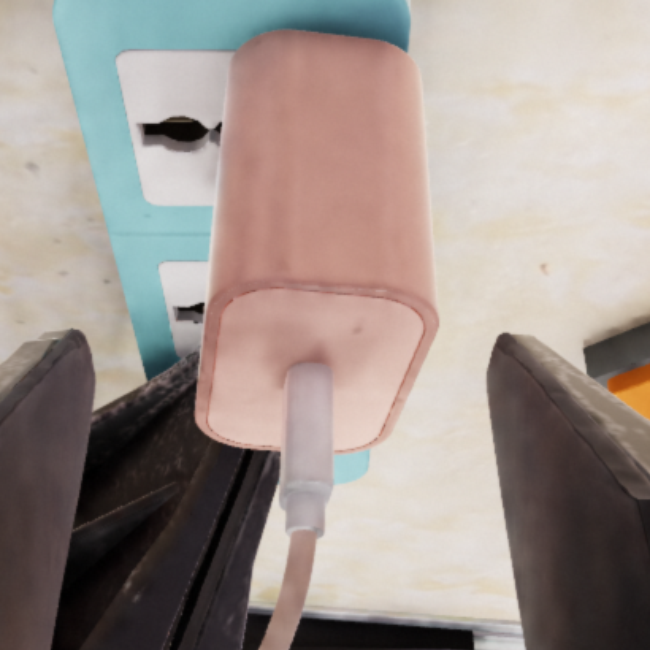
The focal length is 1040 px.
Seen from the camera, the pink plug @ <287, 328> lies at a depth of 12 cm.
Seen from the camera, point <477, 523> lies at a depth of 37 cm.
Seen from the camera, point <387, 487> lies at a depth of 34 cm.
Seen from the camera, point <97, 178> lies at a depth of 17 cm.
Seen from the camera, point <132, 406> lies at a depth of 20 cm.
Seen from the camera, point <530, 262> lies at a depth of 24 cm.
